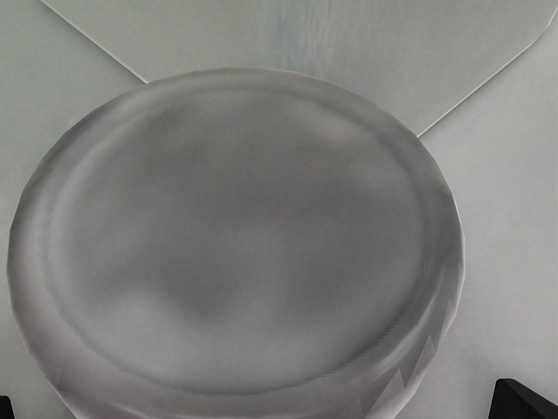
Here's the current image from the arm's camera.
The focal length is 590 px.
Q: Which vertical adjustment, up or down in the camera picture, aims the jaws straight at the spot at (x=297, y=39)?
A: Up
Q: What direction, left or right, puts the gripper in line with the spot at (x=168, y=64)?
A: Left
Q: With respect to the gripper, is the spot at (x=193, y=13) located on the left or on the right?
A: Left
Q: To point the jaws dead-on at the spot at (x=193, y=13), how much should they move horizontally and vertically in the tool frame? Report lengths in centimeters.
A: 1.5cm left / 6.3cm up
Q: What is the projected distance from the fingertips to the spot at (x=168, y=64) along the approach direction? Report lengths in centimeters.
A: 9.1cm
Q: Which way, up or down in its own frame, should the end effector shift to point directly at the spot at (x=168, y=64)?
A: Up
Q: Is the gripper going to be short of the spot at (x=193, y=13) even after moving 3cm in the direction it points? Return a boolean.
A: True
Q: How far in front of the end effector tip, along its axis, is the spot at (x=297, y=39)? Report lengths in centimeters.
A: 4.5cm
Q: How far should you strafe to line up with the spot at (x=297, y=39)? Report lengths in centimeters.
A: 0.9cm right
